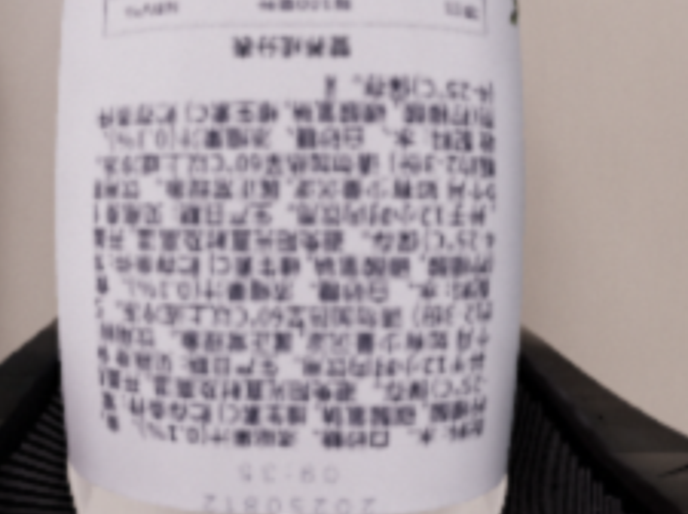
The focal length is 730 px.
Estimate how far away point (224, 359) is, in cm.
7.8
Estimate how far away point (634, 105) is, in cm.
16.5
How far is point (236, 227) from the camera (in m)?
0.08
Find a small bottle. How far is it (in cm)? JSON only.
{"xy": [328, 335], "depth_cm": 7.7}
